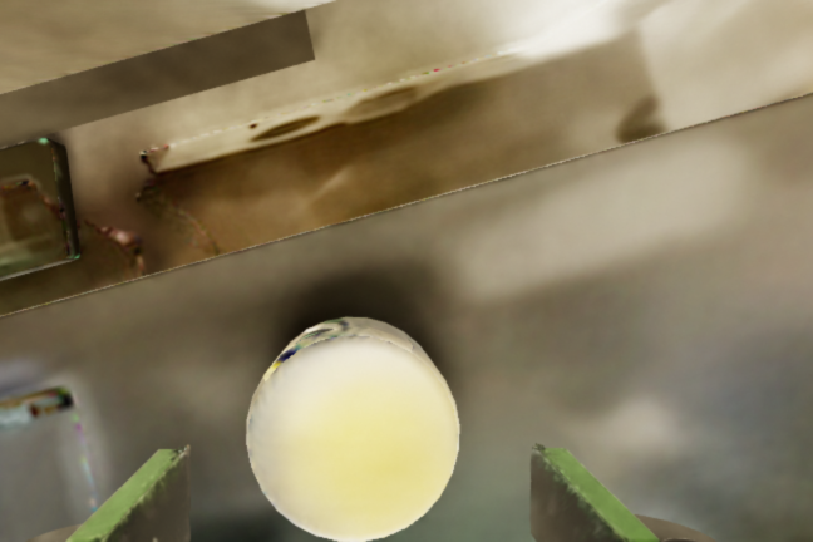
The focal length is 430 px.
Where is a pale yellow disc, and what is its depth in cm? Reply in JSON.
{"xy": [321, 437], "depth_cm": 12.9}
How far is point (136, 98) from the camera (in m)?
0.842
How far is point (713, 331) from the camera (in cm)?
15.9
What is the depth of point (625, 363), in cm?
15.9
